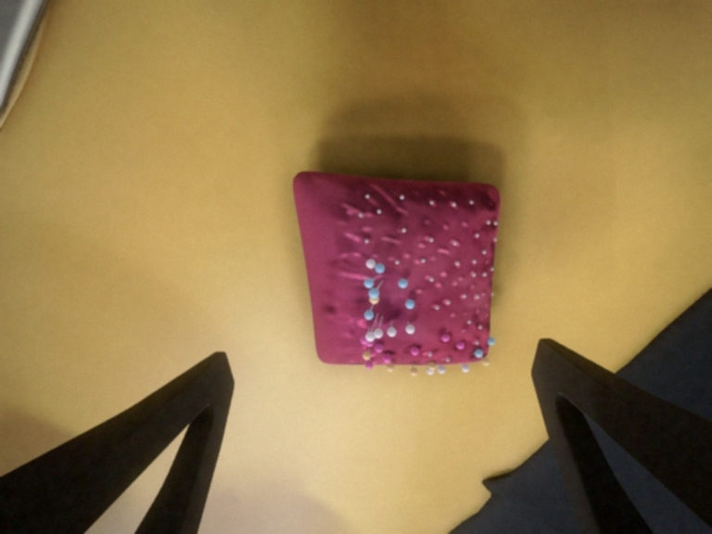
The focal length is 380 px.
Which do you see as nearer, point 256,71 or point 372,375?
point 256,71

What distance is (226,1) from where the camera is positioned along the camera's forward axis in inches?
6.27

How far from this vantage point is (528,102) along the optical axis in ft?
0.537

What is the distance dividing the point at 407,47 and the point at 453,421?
0.191 meters

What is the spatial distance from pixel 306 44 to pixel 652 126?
0.501 ft

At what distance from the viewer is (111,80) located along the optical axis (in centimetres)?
17.1

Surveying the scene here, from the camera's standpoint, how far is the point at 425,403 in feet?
0.699

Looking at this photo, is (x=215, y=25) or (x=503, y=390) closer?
(x=215, y=25)

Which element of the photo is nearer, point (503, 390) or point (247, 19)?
point (247, 19)

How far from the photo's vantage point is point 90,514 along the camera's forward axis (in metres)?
0.061

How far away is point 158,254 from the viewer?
0.196 m

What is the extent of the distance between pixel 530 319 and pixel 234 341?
15.7cm

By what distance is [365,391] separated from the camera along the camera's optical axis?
0.213 m

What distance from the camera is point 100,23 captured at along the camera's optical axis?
16.5 centimetres

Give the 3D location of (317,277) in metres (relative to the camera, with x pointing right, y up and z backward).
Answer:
(-0.017, -0.005, -0.165)

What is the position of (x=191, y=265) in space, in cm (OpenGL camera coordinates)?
(-8.5, 0.1, -19.6)

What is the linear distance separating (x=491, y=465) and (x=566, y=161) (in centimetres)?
17.3
